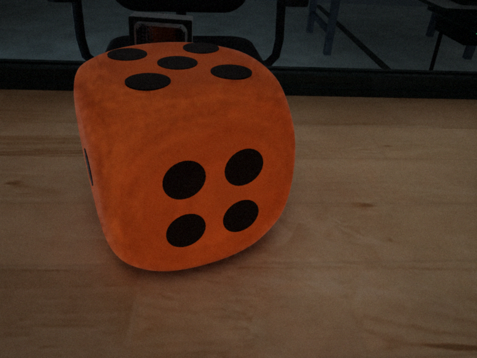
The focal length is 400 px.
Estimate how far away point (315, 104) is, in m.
0.338
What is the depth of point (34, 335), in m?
0.148
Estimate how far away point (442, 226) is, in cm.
21.2
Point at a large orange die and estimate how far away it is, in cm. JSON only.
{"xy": [214, 142], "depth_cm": 14.2}
